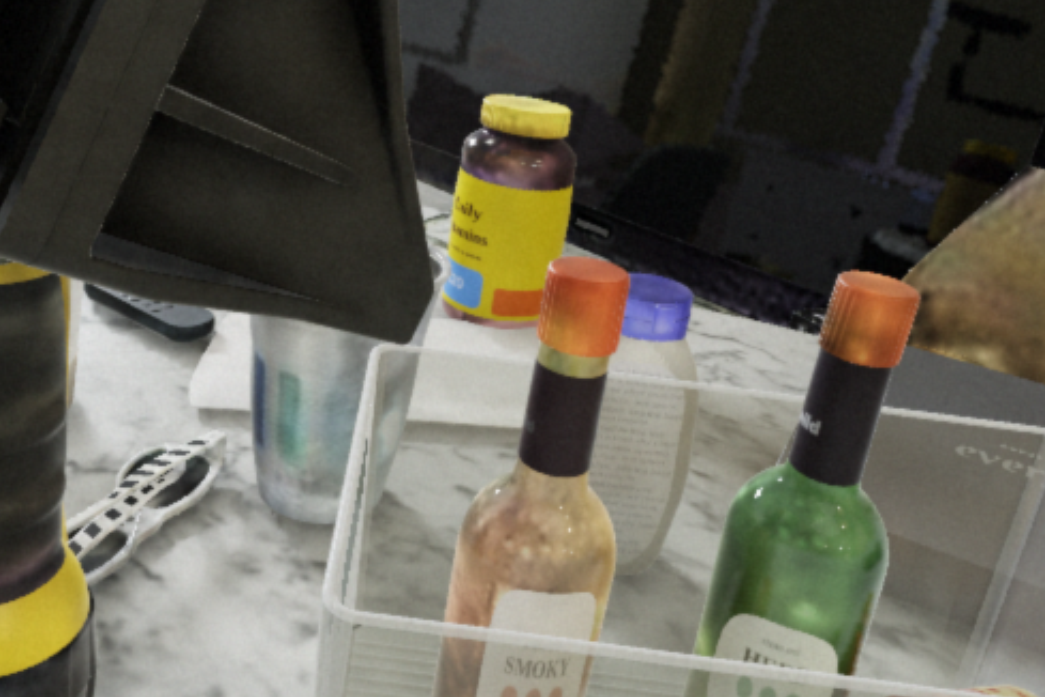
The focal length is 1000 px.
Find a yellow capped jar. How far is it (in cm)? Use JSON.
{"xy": [505, 197], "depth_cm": 67.0}
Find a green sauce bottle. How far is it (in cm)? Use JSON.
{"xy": [798, 593], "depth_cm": 30.7}
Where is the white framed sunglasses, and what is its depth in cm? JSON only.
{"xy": [101, 546], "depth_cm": 42.8}
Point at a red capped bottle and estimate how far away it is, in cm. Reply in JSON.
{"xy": [516, 580], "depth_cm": 28.9}
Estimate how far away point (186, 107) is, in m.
0.118
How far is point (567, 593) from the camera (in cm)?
28.9
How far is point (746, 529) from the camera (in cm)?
31.9
